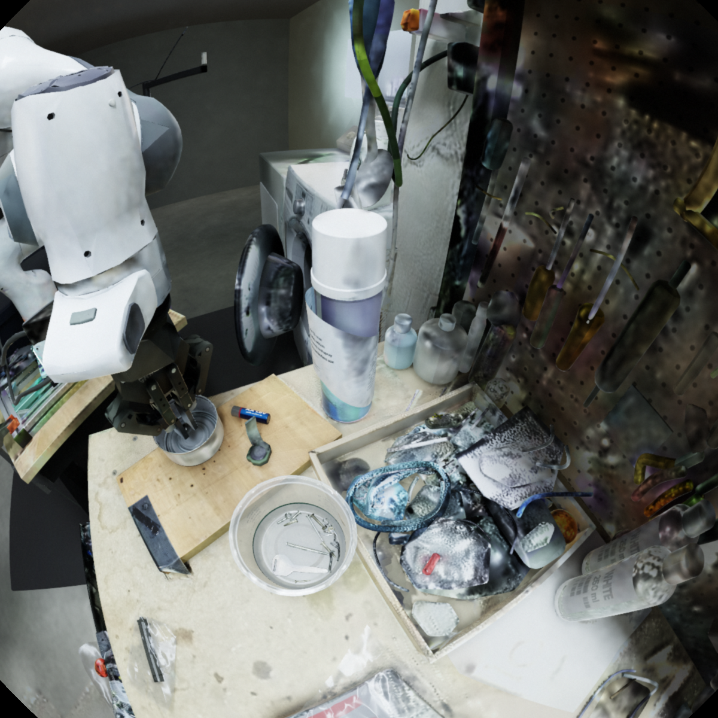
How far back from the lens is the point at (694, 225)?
Looks like 148 millimetres.
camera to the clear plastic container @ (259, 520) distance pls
About 317 millimetres from the camera.
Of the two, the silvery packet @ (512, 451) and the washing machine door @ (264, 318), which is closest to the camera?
The silvery packet sits closer.
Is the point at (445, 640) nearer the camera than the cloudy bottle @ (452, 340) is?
yep
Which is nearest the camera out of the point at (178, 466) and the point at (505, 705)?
Closer: the point at (505, 705)
